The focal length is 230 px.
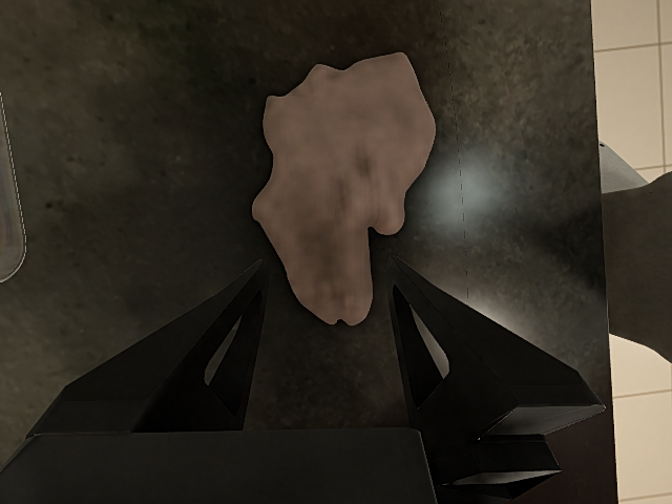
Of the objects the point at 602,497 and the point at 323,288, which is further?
the point at 602,497

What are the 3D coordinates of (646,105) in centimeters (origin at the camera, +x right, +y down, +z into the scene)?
(124.3, -58.7, 92.8)

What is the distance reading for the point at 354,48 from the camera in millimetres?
191

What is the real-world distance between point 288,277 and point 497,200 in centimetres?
19.1

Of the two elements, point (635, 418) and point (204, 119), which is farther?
point (635, 418)

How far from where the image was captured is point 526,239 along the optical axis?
0.202 m

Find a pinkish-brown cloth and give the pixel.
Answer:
(365,162)

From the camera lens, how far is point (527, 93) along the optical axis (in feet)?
0.640

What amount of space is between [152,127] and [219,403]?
0.734 feet

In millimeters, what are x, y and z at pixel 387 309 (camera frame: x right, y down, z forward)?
(46, 50, 203)

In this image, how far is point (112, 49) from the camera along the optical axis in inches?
7.38

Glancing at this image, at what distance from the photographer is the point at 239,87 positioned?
0.191m

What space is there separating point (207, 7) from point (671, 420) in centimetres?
199.1

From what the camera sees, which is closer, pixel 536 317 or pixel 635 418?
pixel 536 317

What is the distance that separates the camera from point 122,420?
41 mm

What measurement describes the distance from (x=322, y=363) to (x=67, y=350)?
221 millimetres

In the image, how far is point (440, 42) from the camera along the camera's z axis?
0.192 metres

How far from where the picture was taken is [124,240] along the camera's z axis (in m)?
0.196
